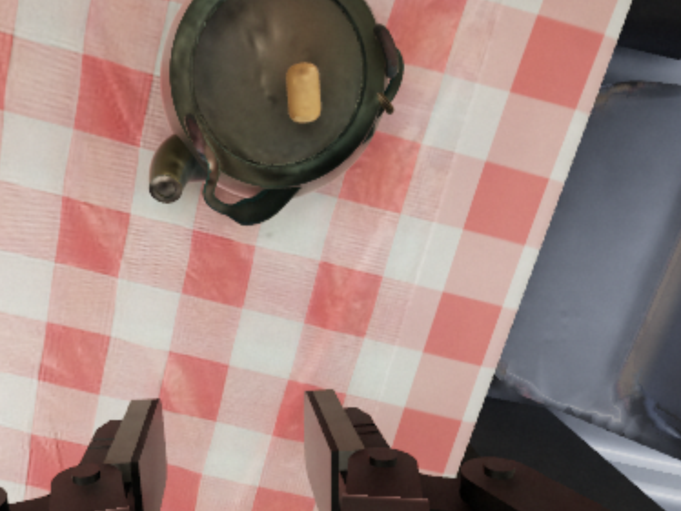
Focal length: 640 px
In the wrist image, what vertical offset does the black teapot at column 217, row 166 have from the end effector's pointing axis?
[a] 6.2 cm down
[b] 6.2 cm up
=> b
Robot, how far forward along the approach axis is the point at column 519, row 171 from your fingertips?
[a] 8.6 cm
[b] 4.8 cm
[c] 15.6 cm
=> c
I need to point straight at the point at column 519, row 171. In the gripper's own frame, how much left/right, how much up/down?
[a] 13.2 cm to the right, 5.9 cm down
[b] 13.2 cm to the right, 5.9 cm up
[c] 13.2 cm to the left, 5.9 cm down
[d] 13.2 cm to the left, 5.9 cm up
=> b
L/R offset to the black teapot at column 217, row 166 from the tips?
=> 0.4 cm to the left
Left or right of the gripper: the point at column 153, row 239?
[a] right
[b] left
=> b
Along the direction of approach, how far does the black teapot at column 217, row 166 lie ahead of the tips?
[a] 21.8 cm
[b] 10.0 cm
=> b
